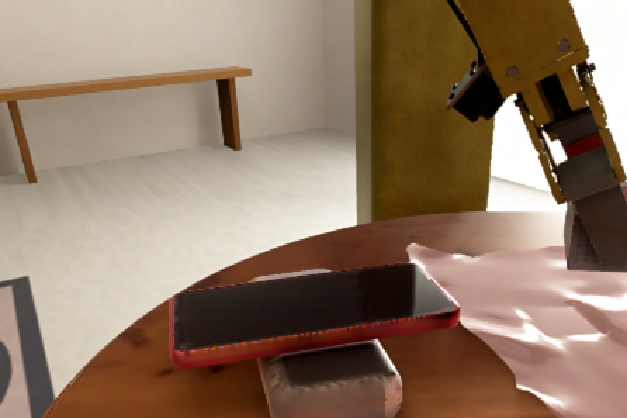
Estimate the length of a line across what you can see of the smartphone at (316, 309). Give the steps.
Physical span: about 16.5 cm
Opposite edges: (170, 332), (444, 290)
Span in pixels = sqrt((444 - 170)^2 + (332 - 290)^2) = 277 px
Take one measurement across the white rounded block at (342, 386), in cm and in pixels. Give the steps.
Physical span: about 7.0 cm
Opposite edges: (267, 399), (400, 377)
Span in pixels = sqrt((400 - 267)^2 + (399 - 377)^2) = 135 px
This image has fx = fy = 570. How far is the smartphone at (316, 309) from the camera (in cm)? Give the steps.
Distance = focal length * physical span / span in pixels = 570 * 16.5 / 277 = 34.0 cm
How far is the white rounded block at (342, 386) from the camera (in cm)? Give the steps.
Distance = focal length * physical span / span in pixels = 570 * 7.0 / 135 = 29.6 cm
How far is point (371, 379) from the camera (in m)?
0.293
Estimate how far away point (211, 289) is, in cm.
37.0
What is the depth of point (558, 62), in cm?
25.9
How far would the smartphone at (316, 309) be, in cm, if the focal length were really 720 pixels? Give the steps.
Distance = focal length * physical span / span in pixels = 720 * 16.5 / 277 = 42.9 cm
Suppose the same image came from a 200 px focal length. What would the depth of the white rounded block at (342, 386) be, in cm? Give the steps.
Distance = focal length * physical span / span in pixels = 200 * 7.0 / 135 = 10.4 cm
